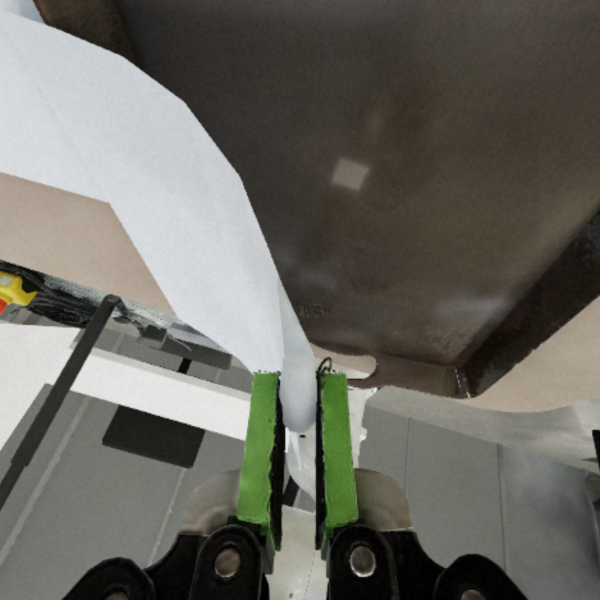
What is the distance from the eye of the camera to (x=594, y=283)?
217 millimetres

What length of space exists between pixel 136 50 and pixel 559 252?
0.264 metres

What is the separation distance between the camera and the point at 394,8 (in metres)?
0.140

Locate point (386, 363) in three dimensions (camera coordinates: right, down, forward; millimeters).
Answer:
(93, 66, 420)

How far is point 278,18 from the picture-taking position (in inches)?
6.05

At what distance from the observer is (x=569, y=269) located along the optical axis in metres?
0.230

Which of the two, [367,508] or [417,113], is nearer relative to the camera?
[367,508]

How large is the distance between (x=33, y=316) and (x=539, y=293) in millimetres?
1415

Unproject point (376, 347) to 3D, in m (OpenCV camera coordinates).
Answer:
(0.081, 0.047, 0.409)

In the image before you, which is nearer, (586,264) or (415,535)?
(415,535)

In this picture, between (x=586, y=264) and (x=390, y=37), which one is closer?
(x=390, y=37)

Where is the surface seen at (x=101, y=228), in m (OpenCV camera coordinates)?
(-0.176, -0.066, 0.345)

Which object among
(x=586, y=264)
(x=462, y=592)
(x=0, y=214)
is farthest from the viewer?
(x=0, y=214)

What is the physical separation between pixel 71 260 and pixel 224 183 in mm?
365

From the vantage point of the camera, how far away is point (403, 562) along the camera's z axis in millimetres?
80

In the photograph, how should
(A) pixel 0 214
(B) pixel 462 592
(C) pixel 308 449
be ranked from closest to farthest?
(B) pixel 462 592 → (A) pixel 0 214 → (C) pixel 308 449

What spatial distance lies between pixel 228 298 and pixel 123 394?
120.7cm

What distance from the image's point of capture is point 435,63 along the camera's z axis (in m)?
0.154

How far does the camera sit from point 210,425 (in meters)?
1.409

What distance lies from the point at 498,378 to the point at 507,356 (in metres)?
0.032

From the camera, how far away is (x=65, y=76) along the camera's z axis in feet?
0.571

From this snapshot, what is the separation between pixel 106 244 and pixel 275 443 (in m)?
0.338

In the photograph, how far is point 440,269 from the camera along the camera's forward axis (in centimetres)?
27.3
